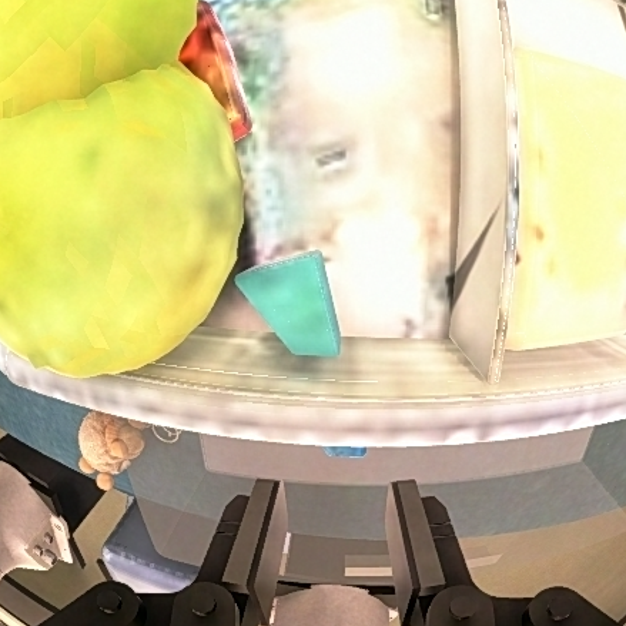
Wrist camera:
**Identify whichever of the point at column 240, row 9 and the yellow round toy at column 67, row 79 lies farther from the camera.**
It would be the point at column 240, row 9.

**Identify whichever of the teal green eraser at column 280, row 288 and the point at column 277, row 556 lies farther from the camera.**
It would be the point at column 277, row 556.

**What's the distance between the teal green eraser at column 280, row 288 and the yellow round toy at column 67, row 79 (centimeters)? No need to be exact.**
Just about 4cm.

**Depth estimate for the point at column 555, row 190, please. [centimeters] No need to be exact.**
It's 4cm away.

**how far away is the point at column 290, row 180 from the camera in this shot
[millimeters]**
The depth is 65mm.

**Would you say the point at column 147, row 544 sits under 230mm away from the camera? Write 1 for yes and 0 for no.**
0

